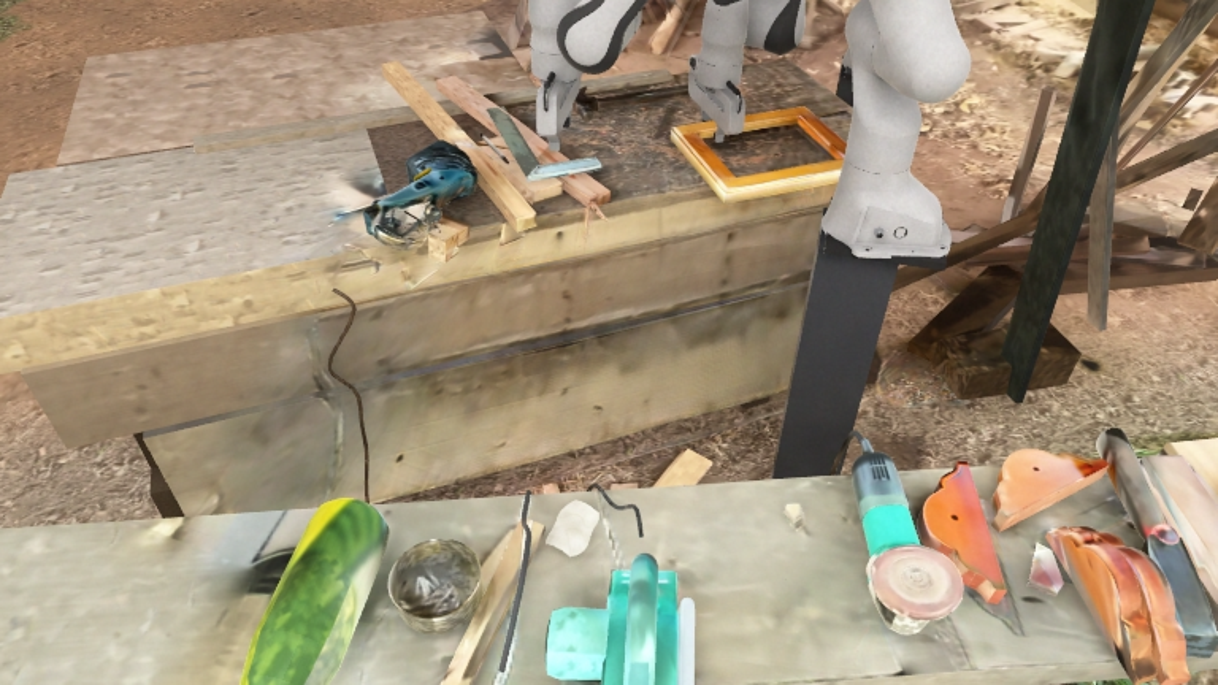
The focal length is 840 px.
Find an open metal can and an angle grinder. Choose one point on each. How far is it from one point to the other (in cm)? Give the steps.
Open metal can: at (451, 592), depth ~ 98.9 cm
Angle grinder: at (915, 582), depth ~ 92.6 cm
Difference in the image plane ~ 52.4 cm
Depth difference = 98.9 - 92.6 = 6.3 cm
Total distance = sqrt(difference in the image plane**2 + depth difference**2) = sqrt(52.4**2 + 6.3**2) = 52.8 cm
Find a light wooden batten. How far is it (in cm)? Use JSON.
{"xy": [505, 187], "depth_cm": 157.5}
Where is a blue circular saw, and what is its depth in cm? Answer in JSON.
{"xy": [427, 195], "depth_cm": 147.4}
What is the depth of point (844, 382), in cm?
166.9
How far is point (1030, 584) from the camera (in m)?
1.023
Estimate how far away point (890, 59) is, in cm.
124.5
